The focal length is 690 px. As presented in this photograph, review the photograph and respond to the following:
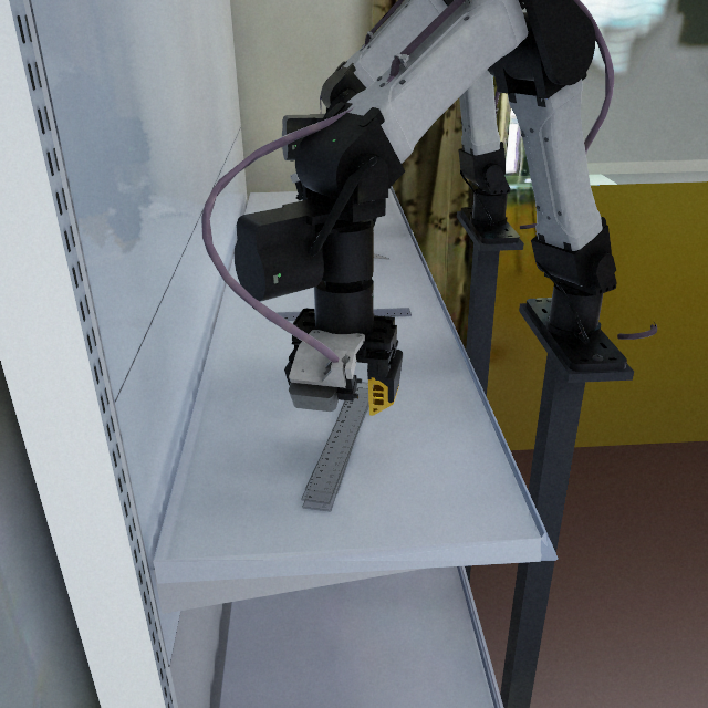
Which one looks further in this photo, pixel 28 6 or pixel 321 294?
pixel 321 294

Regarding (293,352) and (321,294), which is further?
(293,352)

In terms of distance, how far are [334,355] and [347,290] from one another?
0.083 meters

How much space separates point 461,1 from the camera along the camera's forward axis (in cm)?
60.9

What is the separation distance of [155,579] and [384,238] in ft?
2.839

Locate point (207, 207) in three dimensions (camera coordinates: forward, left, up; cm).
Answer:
(58.1, 12.4, 12.4)

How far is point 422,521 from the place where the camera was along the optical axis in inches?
24.60

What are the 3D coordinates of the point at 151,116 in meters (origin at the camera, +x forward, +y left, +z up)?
(0.679, 0.201, 0.235)

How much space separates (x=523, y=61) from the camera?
66.6 centimetres

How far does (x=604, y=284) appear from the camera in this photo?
84.1 cm

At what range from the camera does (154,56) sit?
2.313 ft

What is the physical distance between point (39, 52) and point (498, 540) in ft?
1.652

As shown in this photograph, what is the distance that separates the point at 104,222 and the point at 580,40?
469mm

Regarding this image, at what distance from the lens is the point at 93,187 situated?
491mm

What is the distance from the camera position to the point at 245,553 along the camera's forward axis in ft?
1.943

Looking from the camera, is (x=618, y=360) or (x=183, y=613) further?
(x=618, y=360)

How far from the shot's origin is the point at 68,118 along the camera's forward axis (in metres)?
0.445
